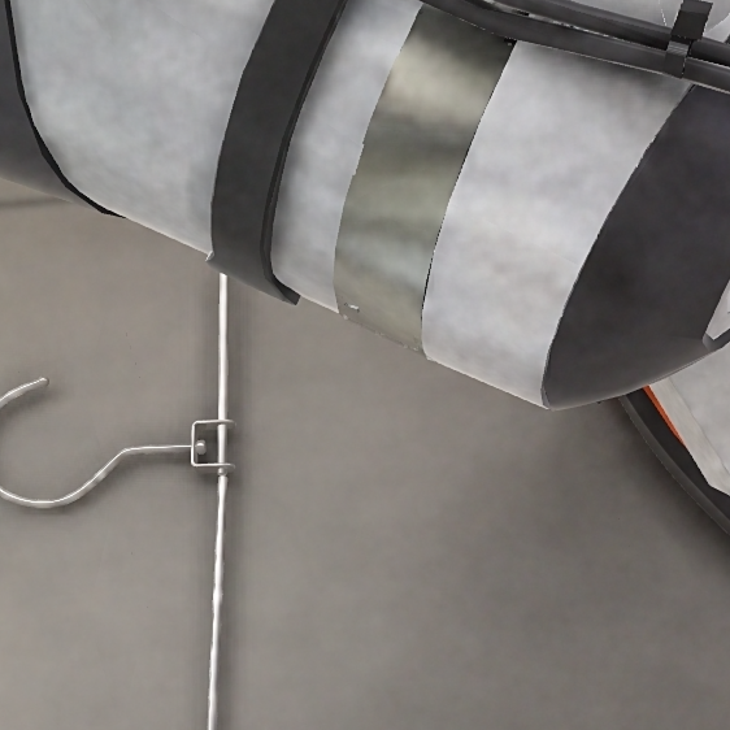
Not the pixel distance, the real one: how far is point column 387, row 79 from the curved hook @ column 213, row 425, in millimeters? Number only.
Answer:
334
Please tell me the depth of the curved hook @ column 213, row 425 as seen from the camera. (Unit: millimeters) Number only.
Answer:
757
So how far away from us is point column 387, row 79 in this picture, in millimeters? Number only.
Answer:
435
